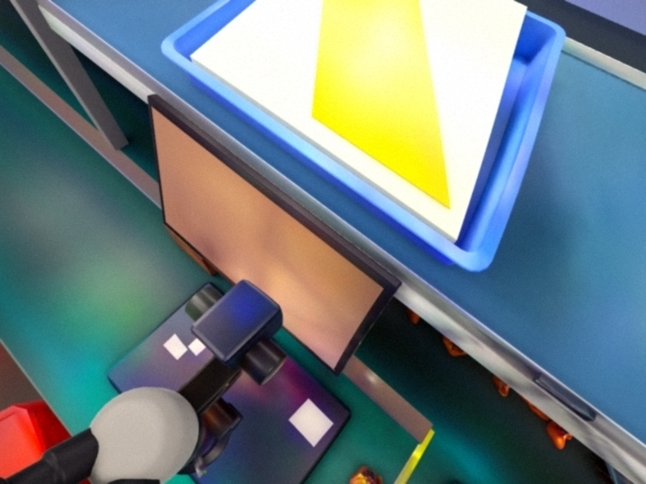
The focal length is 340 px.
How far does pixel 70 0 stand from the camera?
0.600 metres

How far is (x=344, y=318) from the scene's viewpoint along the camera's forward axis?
45.8 cm

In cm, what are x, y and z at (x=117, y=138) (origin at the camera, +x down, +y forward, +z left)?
(-26.9, 87.3, 53.2)

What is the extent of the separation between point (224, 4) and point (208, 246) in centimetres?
39.0

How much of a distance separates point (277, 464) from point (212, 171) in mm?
494

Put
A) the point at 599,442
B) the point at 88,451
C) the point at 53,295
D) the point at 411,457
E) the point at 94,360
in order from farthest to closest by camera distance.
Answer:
the point at 53,295 > the point at 94,360 > the point at 411,457 > the point at 599,442 > the point at 88,451

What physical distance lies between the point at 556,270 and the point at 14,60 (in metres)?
1.495

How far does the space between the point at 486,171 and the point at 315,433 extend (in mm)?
518

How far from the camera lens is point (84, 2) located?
0.599m

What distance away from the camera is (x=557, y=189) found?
1.535 feet

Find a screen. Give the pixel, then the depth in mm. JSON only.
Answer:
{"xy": [254, 217], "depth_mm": 466}

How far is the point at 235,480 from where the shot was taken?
1.837 ft

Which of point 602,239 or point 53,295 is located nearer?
point 602,239

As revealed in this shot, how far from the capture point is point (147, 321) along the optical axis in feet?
2.273

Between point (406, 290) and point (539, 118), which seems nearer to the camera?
point (406, 290)

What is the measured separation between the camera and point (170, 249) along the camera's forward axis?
772 millimetres

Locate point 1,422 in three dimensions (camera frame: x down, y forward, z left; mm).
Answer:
(433, 809, 771)

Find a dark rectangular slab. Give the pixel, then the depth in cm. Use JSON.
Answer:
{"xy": [219, 371], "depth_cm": 37.9}

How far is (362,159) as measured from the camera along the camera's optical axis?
0.403 metres
